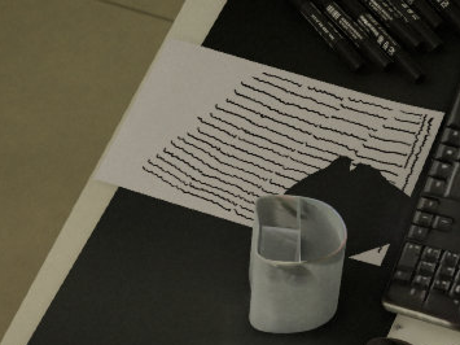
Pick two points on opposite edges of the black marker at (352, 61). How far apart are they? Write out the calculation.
Actual span ≈ 4.2 cm
Edges: (336, 43), (362, 72)
Apparent span = sqrt((362 - 336)^2 + (72 - 43)^2) = 39 px
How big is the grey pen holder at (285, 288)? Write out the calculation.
Actual span ≈ 12.9 cm
Edges: (291, 333), (302, 197)
Apparent span = sqrt((302 - 291)^2 + (333 - 197)^2) = 136 px
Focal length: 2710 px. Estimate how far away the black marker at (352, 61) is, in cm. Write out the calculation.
Depth = focal length * actual span / apparent span = 2710 * 4.2 / 39 = 291.8 cm
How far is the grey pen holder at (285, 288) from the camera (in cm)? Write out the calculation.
Depth = focal length * actual span / apparent span = 2710 * 12.9 / 136 = 257.1 cm
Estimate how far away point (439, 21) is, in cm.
281.3
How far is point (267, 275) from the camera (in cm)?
248.9
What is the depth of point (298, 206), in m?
2.518
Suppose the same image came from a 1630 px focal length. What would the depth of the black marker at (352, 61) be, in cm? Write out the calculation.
Depth = focal length * actual span / apparent span = 1630 * 4.2 / 39 = 175.5 cm
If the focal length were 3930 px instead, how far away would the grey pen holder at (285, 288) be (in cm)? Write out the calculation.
Depth = focal length * actual span / apparent span = 3930 * 12.9 / 136 = 372.8 cm
